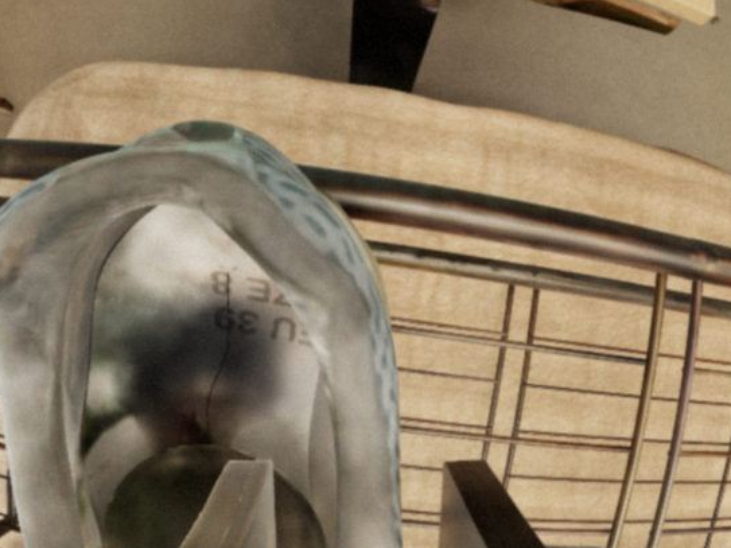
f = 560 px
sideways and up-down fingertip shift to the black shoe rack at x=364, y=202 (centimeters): right: 0 / up: 6
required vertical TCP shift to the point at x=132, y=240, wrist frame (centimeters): up: 5
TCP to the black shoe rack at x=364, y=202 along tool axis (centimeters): 8
